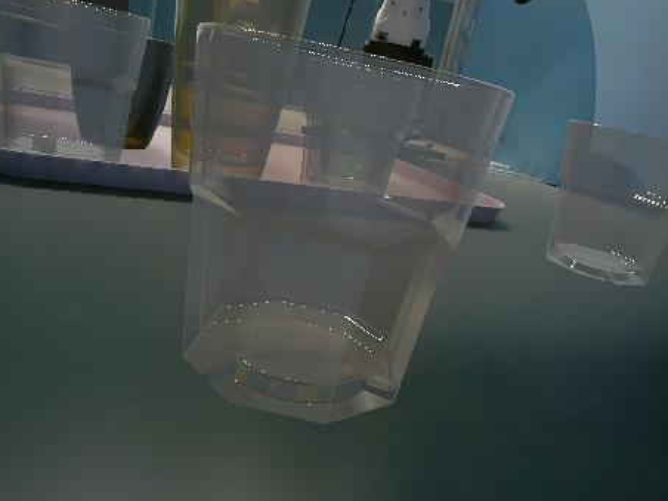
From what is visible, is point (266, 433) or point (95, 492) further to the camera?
point (266, 433)

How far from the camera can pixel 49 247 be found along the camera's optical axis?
23.0cm

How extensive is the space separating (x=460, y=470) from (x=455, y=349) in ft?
0.244

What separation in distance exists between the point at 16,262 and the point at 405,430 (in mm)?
147

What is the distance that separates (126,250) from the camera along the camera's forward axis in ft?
0.801

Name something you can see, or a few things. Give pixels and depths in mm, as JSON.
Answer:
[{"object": "clear glass", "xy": [352, 147], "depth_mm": 124}]

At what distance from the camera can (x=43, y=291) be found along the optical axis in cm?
19.3

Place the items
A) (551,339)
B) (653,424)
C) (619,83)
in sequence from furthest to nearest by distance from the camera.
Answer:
(619,83) > (551,339) > (653,424)

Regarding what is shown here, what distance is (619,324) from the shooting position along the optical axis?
0.288 m

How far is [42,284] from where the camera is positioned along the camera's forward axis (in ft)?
0.648

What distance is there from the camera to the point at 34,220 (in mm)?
255

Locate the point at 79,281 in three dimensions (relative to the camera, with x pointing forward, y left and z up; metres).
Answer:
(0.206, 0.088, -0.011)

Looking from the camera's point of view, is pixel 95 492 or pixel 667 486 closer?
pixel 95 492

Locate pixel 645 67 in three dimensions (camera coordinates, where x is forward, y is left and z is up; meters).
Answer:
(0.809, -0.429, 0.252)

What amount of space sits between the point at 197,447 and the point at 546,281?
0.833ft

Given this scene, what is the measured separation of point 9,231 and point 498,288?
225 millimetres

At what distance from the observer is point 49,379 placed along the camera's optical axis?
0.485 ft

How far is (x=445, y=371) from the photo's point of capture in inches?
7.79
